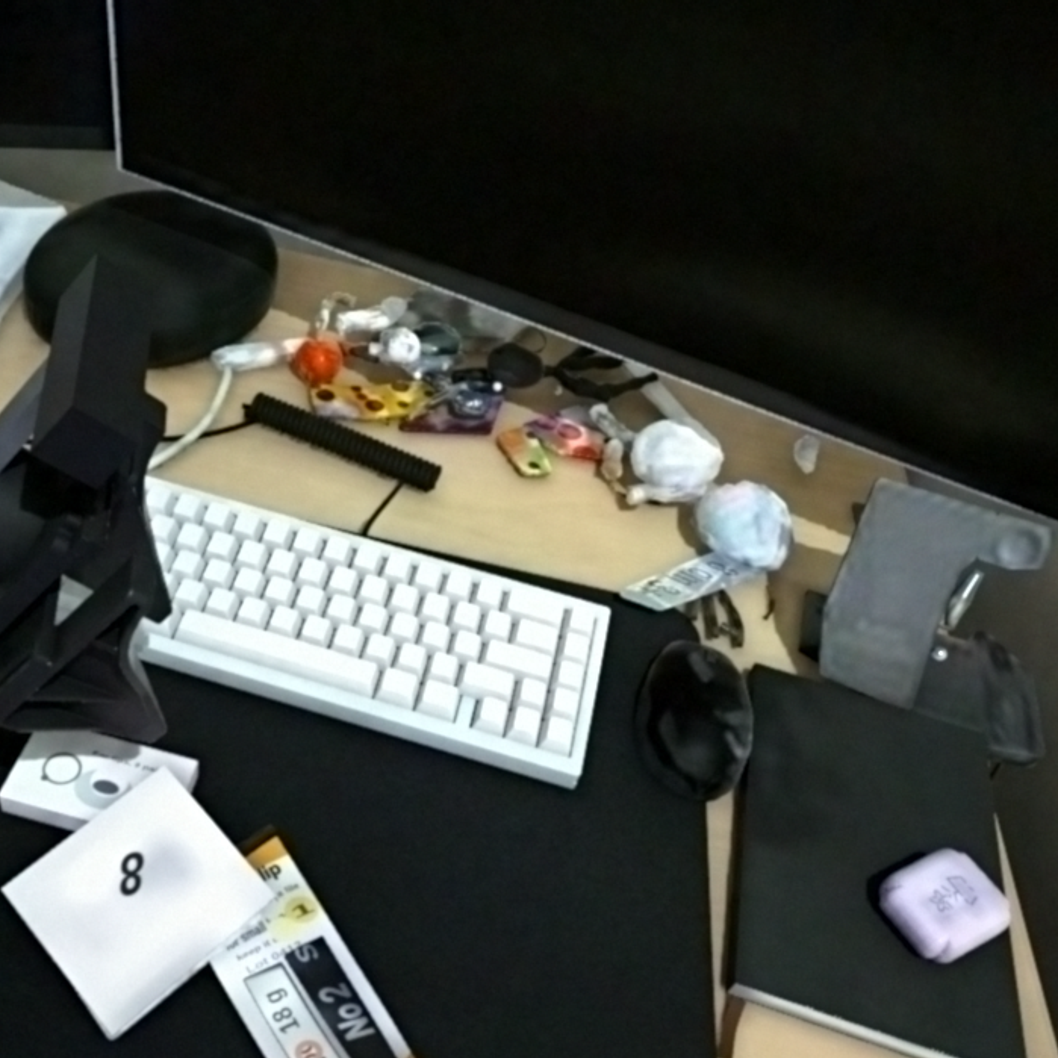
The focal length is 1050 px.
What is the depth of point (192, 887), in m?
0.493
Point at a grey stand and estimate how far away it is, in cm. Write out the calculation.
Pixel: (872, 622)
Edges: (913, 711), (974, 505)
Span in pixels = sqrt((974 - 913)^2 + (711 - 505)^2) = 215 px
Physical span ≈ 13.1 cm
Depth = focal length * physical span / span in pixels = 1050 * 13.1 / 215 = 64.0 cm
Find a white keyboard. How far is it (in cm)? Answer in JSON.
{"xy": [519, 680], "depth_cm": 60.5}
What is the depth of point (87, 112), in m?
0.758
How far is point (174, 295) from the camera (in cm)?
77.5
